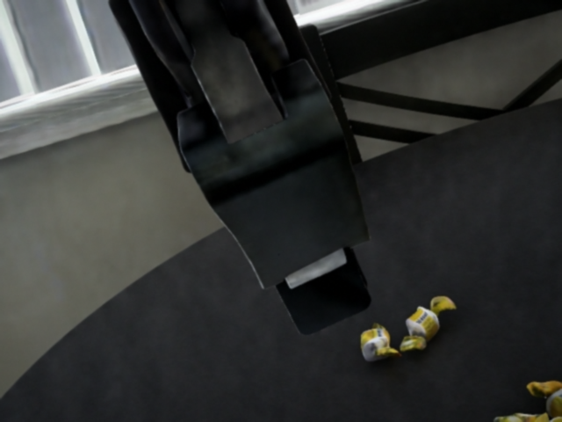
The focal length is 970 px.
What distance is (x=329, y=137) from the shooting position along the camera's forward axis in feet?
0.547

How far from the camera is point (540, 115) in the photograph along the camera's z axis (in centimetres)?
102.6

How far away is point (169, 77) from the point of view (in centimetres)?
20.6

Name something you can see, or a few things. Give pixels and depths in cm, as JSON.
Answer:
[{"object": "wrapped candy", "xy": [374, 345], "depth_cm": 58.4}]

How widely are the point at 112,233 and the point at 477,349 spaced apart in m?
0.697

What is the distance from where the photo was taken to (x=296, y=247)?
20.0cm

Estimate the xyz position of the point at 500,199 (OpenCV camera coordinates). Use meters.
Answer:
(0.183, -0.010, 0.810)

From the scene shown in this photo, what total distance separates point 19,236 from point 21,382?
0.484 metres

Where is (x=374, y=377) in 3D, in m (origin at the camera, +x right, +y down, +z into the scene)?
(0.055, 0.098, 0.573)

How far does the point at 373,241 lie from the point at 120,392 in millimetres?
253

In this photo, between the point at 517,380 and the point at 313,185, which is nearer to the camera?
the point at 313,185

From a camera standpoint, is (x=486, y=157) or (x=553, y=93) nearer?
(x=486, y=157)

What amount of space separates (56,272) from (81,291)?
0.038 m

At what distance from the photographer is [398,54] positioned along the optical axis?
1133 mm

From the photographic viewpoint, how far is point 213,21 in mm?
179

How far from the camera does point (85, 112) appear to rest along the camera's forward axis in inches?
44.31

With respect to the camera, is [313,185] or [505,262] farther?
[505,262]

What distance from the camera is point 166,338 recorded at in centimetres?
71.6
